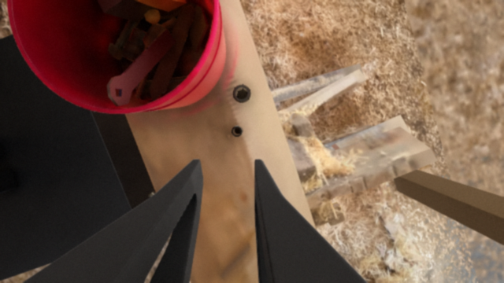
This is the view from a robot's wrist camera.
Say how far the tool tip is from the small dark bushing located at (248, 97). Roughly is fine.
11 cm.
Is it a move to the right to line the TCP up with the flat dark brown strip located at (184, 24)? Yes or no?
No.
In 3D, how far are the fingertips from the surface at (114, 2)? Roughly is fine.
15 cm.
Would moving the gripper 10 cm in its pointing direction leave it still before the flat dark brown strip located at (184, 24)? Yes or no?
Yes.
